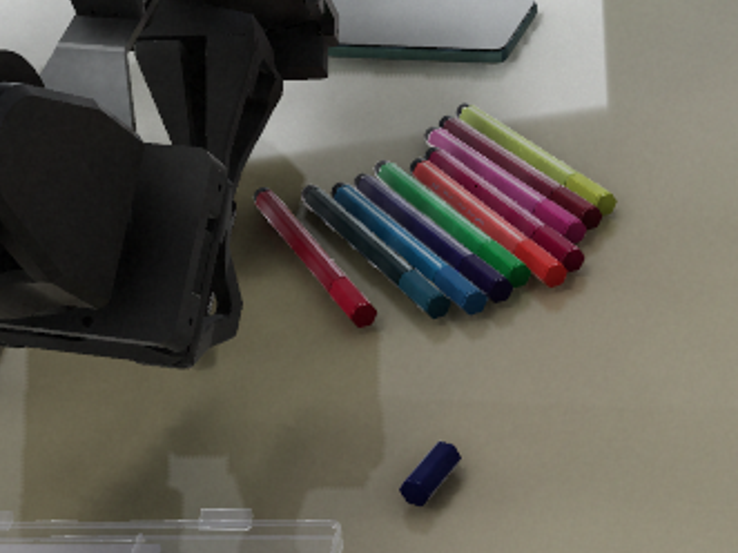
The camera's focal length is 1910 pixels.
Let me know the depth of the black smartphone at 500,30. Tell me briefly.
Approximately 1019mm.
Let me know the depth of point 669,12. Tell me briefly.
Approximately 1040mm.
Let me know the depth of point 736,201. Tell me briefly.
Approximately 840mm.
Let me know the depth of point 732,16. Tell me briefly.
Approximately 1026mm.
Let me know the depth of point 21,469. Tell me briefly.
Approximately 716mm.
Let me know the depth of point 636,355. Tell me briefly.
Approximately 738mm.
